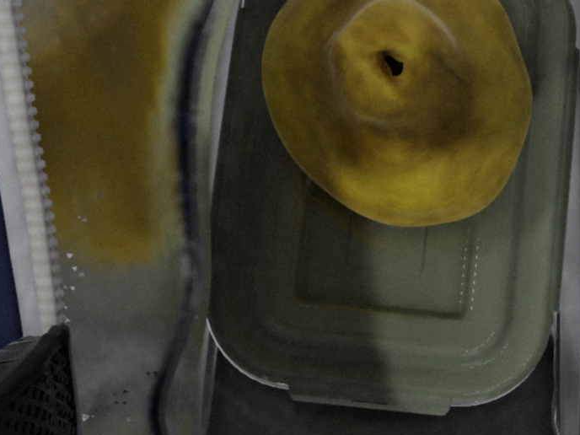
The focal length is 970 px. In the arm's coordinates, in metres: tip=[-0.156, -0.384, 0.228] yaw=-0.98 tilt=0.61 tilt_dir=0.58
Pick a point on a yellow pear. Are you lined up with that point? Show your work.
Yellow pear: pixel (362, 83)
Spot straight below the gripper: (420, 412)
Gap right in the image ≈ -0.015 m
Gap up in the image ≈ 0.065 m
Image right, in the arm's axes = (cos(yaw), sin(yaw)) = (cos(-0.98), sin(-0.98)) = (0.557, -0.830)
Image up, in the arm's axes = (-sin(yaw), cos(yaw)) = (0.830, 0.557)
Move = gap right * image right + gap up * image up = -0.015 * (0.557, -0.830) + 0.065 * (0.830, 0.557) = (0.046, 0.049) m
Target = tip + move = (-0.156, -0.384) + (0.046, 0.049) = (-0.110, -0.335) m
Distance to move = sqrt(0.046^2 + 0.049^2) = 0.067 m
Lined up (within 0.02 m)? 0.067 >= 0.02, so no
